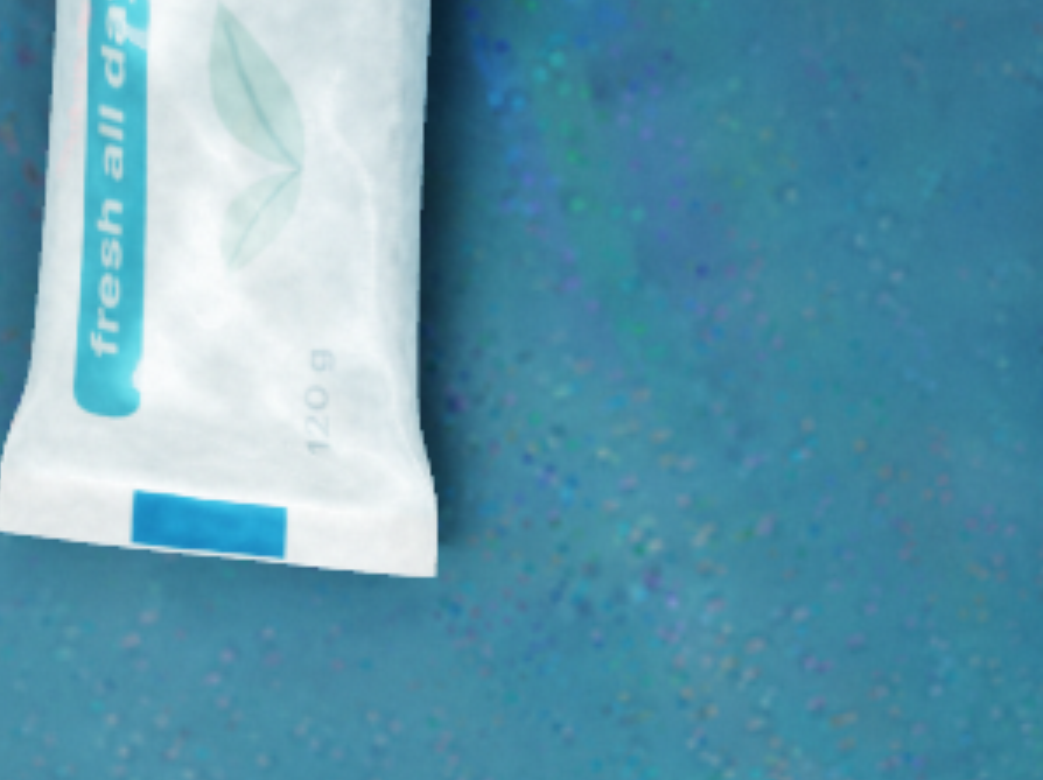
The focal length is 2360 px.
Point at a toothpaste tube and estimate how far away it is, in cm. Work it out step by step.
Location: (208, 271)
Endpoints: (49, 117), (422, 122)
Span in pixels = √((422 − 49)² + (122 − 117)²) = 373 px
True span ≈ 4.0 cm
Depth = focal length × true span ÷ span in pixels = 2360 × 4.0 ÷ 373 = 25.3 cm
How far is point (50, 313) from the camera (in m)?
0.265
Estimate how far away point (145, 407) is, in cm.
26.8
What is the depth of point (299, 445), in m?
0.272
